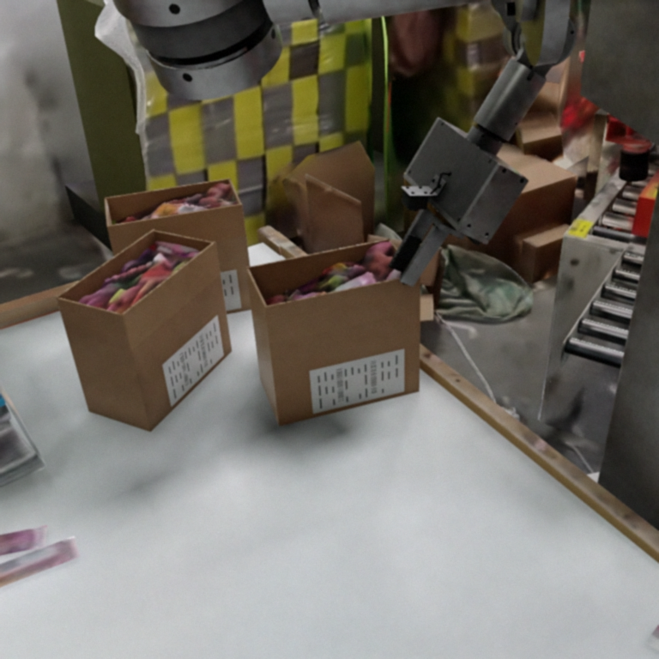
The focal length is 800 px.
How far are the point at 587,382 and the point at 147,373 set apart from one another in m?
1.117

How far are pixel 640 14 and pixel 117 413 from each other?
30.07 inches

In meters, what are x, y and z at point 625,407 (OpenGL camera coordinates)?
(0.331, -0.087, -0.892)

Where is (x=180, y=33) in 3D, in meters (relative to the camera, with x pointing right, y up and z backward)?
(-0.108, 0.214, -0.577)

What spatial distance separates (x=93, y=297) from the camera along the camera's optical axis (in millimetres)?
1021

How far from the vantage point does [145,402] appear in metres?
1.011

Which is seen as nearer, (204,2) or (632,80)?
(204,2)

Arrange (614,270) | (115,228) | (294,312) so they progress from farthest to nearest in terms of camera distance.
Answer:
(614,270)
(115,228)
(294,312)

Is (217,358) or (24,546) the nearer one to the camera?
(24,546)

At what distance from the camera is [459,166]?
893 mm

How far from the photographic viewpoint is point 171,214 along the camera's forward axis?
1.190m

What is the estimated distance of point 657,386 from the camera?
0.820 m

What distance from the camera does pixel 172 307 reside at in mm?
1019

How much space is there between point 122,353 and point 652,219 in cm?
61.8

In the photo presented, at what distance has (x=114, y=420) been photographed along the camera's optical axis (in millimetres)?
1060

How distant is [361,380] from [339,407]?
4.8 centimetres

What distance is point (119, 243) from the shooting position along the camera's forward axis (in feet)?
3.781

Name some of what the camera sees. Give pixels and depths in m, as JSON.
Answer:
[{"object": "silver roller conveyor", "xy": [613, 357], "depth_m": 1.285}]
